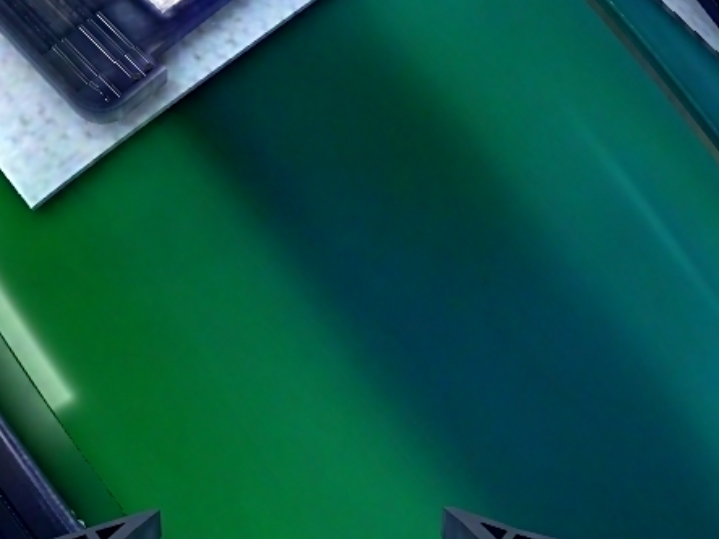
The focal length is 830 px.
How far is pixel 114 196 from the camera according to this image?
0.310 metres

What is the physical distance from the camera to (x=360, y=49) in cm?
34.8

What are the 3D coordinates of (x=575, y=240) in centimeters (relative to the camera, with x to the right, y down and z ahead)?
(9.3, -1.2, 34.7)

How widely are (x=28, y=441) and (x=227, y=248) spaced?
10.5 cm

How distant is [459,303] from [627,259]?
0.083 metres

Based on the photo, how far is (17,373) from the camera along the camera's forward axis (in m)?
0.283

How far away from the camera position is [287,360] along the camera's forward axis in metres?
0.309

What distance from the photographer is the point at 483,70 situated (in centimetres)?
35.8

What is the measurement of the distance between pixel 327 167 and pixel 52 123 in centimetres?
11.2

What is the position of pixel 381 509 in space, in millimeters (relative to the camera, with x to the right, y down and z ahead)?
(9, 90, 303)

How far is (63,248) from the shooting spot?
0.301 meters

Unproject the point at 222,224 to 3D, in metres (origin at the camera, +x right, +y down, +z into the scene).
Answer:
(-0.053, -0.018, 0.317)

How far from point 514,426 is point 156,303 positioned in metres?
0.148

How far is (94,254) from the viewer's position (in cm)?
30.3

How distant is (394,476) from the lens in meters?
0.307

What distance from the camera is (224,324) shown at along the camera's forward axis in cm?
30.7
